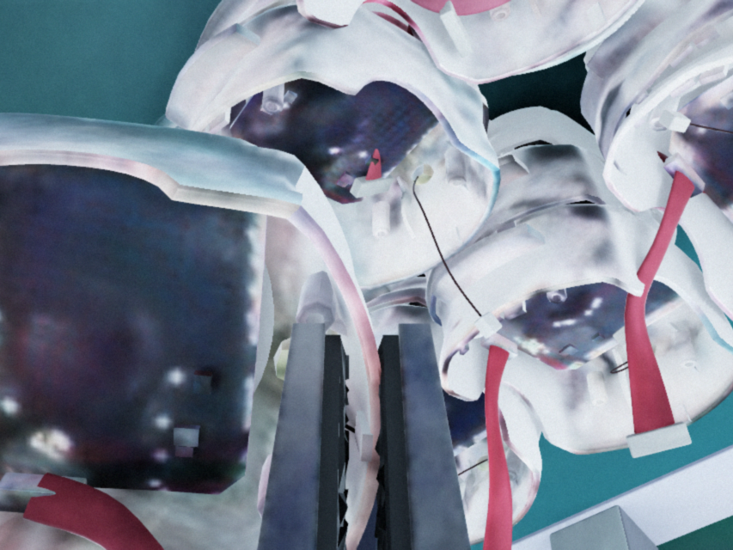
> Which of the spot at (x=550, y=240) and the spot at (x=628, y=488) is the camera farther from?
The spot at (x=628, y=488).
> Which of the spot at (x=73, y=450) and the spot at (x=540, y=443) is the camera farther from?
The spot at (x=540, y=443).
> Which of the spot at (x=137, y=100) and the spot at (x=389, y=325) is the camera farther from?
The spot at (x=137, y=100).
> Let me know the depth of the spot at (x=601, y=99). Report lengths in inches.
9.2 in.
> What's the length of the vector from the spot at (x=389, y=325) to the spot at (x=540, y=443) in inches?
6.4 in.
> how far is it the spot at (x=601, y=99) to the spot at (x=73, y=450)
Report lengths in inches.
6.8 in.
